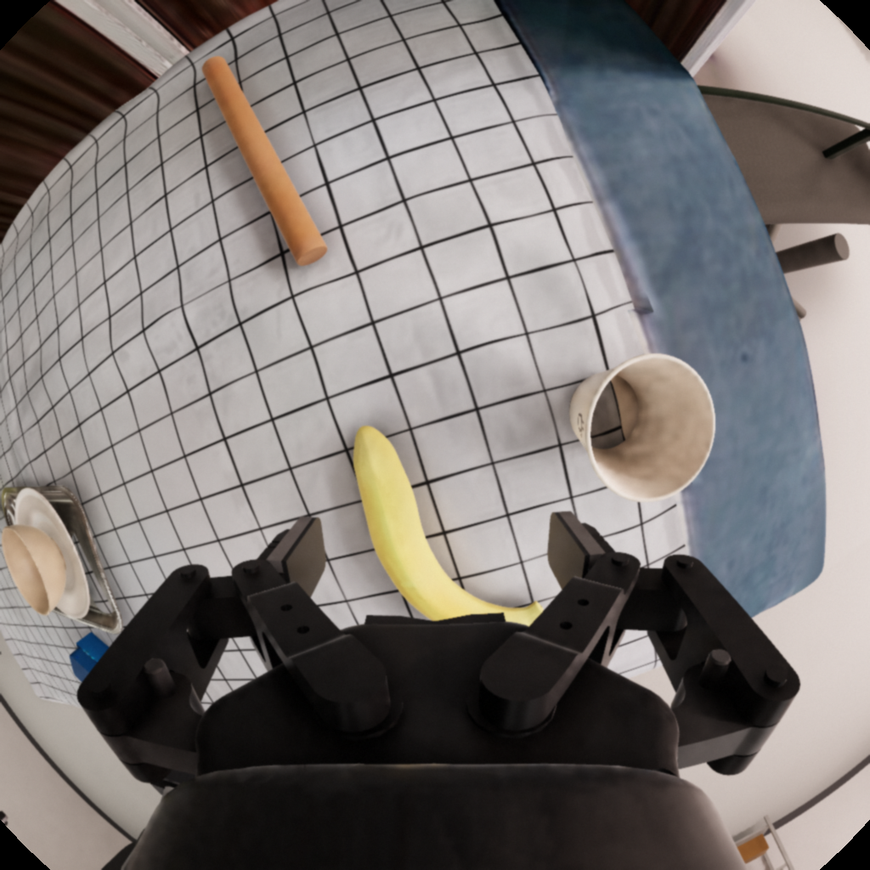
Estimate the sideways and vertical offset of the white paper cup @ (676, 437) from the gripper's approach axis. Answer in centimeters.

14.0 cm to the right, then 2.4 cm up

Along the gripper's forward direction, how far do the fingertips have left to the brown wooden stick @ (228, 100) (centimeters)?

about 12.0 cm

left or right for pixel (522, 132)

right

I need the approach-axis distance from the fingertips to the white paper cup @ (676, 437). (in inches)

about 2.4 in

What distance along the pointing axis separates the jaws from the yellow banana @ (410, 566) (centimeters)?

about 9.3 cm

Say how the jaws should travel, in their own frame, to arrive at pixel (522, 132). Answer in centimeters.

6.2 cm to the right, then 23.5 cm up, then 12.4 cm forward

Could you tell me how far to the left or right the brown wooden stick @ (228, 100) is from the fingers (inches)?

6.6 in to the left

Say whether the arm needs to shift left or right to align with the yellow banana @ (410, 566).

left

